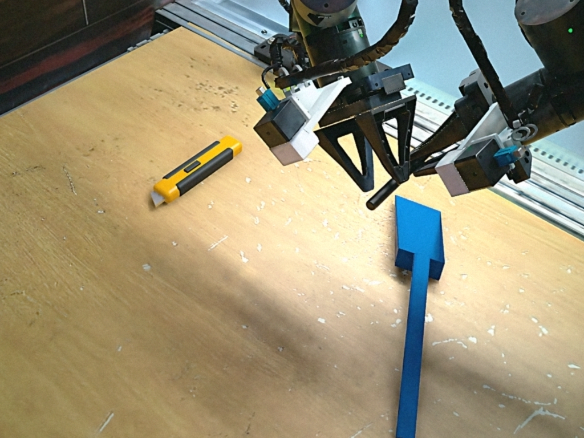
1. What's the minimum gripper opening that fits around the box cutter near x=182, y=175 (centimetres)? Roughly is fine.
3 cm
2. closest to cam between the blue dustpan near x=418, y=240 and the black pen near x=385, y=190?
the black pen
